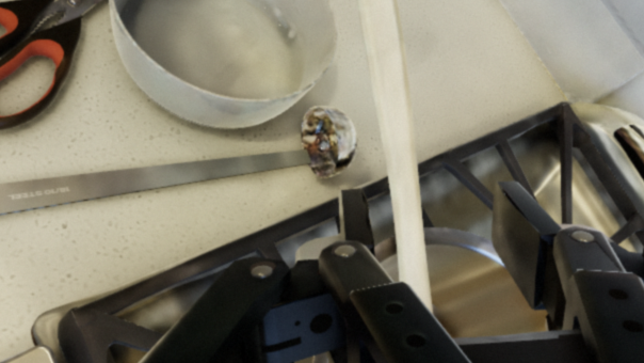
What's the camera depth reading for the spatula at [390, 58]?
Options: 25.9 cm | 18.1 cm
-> 25.9 cm
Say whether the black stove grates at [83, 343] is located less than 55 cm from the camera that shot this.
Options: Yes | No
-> Yes
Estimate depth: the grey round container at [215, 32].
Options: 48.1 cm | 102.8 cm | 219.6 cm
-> 48.1 cm
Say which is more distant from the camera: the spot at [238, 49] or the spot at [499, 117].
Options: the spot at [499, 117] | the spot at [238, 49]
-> the spot at [499, 117]
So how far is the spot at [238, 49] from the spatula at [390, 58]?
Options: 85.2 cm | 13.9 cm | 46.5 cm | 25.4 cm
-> 25.4 cm
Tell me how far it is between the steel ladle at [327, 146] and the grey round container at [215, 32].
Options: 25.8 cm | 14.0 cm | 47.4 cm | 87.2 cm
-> 14.0 cm
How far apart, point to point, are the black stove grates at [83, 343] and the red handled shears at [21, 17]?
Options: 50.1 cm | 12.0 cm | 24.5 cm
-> 24.5 cm
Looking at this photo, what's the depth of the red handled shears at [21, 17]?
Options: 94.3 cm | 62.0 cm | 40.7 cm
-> 40.7 cm
